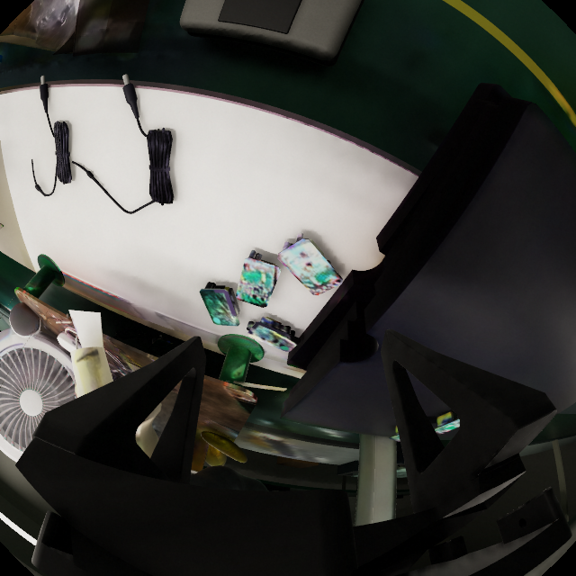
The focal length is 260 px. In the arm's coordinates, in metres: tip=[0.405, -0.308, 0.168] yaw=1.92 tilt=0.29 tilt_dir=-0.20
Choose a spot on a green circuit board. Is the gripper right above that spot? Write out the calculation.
Green circuit board: at (260, 291)
Where the gripper would land: (313, 199)
Gap right in the image ≈ -0.054 m
Gap up in the image ≈ -0.102 m
Image right, in the arm's axes = (cos(yaw), sin(yaw)) = (cos(1.92), sin(1.92)) = (-0.342, 0.940)
Image up, in the arm's axes = (-sin(yaw), cos(yaw)) = (-0.940, -0.342)
Move = gap right × image right + gap up × image up = -0.054 × (-0.342, 0.940) + (-0.102) × (-0.940, -0.342) = (0.114, -0.016) m
Target = tip + move = (0.405, -0.308) + (0.114, -0.016) = (0.519, -0.324) m
Distance to move = √(0.114² + (-0.016)²) = 0.115 m
Lined up (within 0.02 m)? 0.115 ≥ 0.02, so no
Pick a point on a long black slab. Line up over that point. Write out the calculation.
Long black slab: at (312, 339)
Where the gripper would land: (313, 199)
Gap right in the image ≈ 0.008 m
Gap up in the image ≈ -0.175 m
Image right, in the arm's axes = (cos(yaw), sin(yaw)) = (cos(1.92), sin(1.92)) = (-0.342, 0.940)
Image up, in the arm's axes = (-sin(yaw), cos(yaw)) = (-0.940, -0.342)
Move = gap right × image right + gap up × image up = 0.008 × (-0.342, 0.940) + (-0.175) × (-0.940, -0.342) = (0.162, 0.067) m
Target = tip + move = (0.405, -0.308) + (0.162, 0.067) = (0.567, -0.241) m
Distance to move = √(0.162² + 0.067²) = 0.175 m
Lined up already (within 0.02 m)? 0.175 ≥ 0.02, so no
